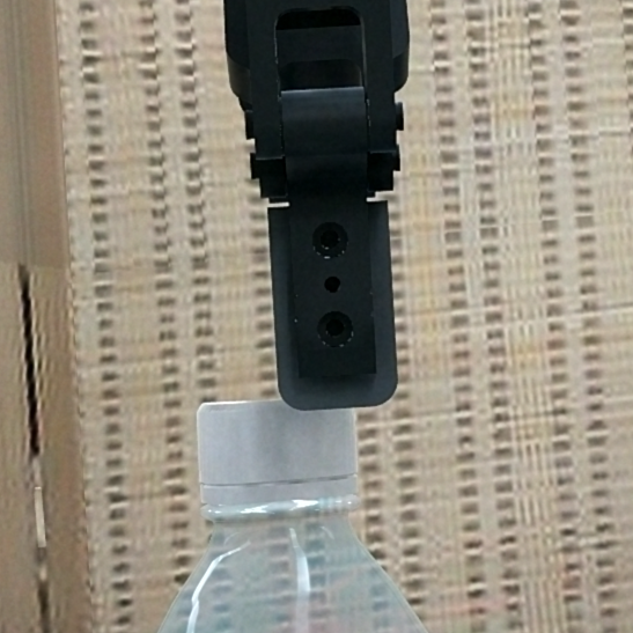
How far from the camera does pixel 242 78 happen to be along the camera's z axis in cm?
33.9

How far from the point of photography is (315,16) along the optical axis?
1.140ft

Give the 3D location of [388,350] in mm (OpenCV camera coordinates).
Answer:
(13, 6, 336)

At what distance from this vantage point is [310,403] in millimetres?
336

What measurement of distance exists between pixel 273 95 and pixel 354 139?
16mm

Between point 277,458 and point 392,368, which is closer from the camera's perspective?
point 392,368

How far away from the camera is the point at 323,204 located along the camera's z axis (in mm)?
327

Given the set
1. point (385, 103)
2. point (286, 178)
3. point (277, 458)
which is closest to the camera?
point (385, 103)

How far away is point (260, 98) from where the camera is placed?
308 mm

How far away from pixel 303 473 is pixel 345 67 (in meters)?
0.081

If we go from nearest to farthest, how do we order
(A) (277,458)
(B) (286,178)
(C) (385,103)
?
1. (C) (385,103)
2. (B) (286,178)
3. (A) (277,458)

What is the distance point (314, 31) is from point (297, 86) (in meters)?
0.011

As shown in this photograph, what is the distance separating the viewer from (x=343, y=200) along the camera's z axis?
0.327 metres

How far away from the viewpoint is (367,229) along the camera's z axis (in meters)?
0.328

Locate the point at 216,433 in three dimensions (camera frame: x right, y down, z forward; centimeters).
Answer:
(-2.0, 2.3, 36.7)

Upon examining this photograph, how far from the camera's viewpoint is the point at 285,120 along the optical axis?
1.013ft

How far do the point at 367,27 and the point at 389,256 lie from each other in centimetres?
4.7

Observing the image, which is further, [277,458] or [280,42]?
[277,458]

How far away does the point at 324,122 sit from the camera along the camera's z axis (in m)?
0.309

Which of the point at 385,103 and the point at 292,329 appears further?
the point at 292,329

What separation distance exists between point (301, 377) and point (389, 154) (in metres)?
0.043

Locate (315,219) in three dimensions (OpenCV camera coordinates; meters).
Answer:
(0.000, -0.017, 0.328)
